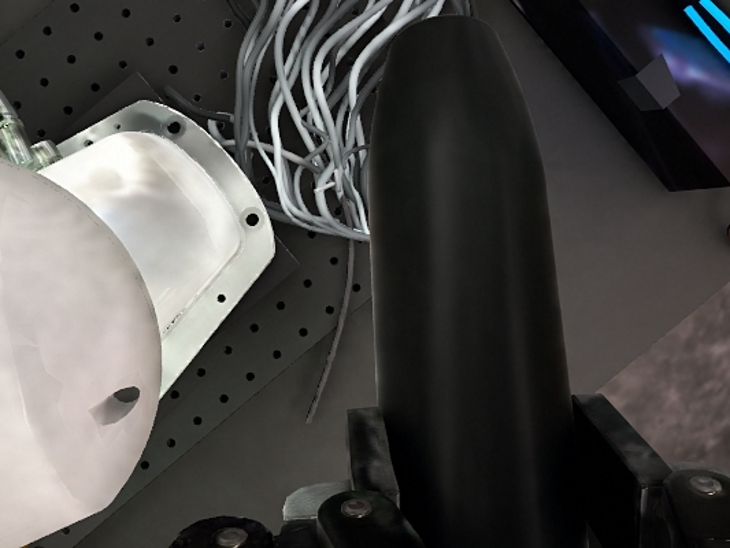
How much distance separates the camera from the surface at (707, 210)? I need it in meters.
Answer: That's 0.628 meters.
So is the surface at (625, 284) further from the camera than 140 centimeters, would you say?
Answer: No
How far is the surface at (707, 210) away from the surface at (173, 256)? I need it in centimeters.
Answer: Around 40.5 centimeters, point to point.
